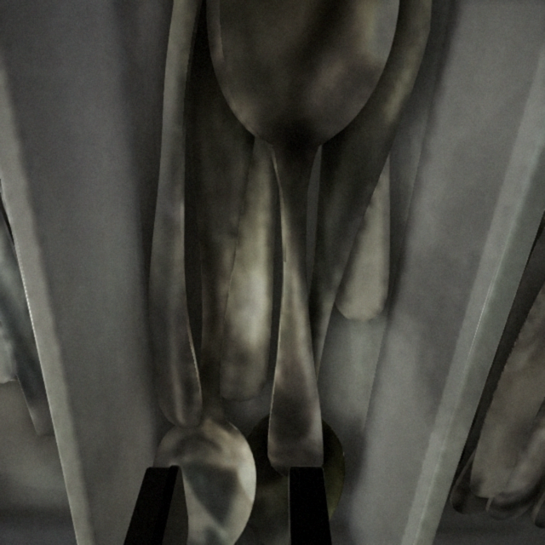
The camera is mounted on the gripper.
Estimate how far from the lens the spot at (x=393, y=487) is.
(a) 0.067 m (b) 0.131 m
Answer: b
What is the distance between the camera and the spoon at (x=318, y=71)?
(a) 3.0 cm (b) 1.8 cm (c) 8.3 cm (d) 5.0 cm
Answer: c
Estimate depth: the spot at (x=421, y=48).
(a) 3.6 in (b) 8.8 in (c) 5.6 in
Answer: a
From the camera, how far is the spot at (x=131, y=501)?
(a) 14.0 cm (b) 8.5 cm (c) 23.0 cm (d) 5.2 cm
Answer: a
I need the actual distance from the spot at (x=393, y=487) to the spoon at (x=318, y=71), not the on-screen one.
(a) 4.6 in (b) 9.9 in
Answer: a
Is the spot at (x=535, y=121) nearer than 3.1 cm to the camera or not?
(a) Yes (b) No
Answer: b
